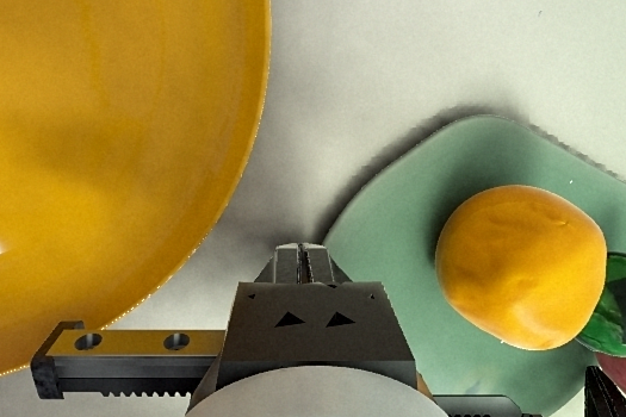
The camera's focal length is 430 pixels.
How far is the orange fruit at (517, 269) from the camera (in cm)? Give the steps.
True span ≈ 6.1 cm
Edges: (486, 332), (555, 194)
Span in the image = √((555 - 486)² + (332 - 194)²) = 154 px
Depth = focal length × true span / span in the image = 430 × 6.1 / 154 = 17.0 cm
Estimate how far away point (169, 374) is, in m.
0.096
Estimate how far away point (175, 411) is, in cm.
19.5
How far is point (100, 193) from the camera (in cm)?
13.7
